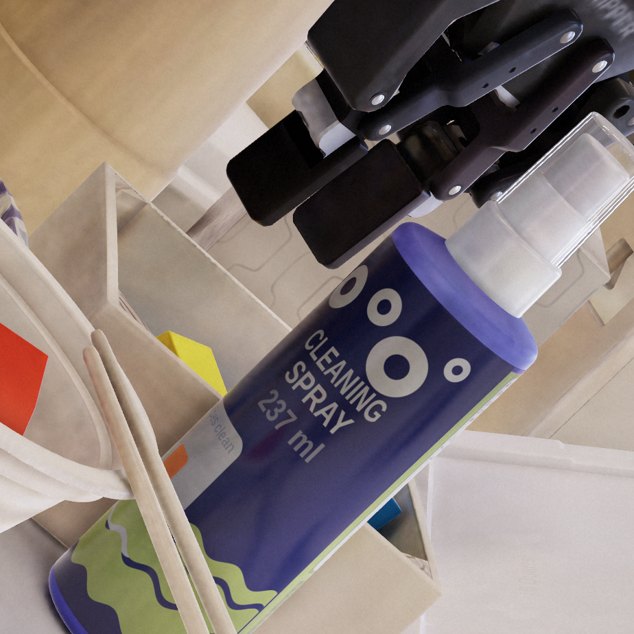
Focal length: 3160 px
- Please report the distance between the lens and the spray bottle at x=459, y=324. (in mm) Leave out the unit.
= 799
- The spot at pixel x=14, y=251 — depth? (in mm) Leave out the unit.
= 834
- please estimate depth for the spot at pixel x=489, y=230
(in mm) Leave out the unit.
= 808
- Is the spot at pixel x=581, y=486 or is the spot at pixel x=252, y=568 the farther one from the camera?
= spot at pixel x=581, y=486
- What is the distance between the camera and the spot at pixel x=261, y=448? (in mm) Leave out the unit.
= 812
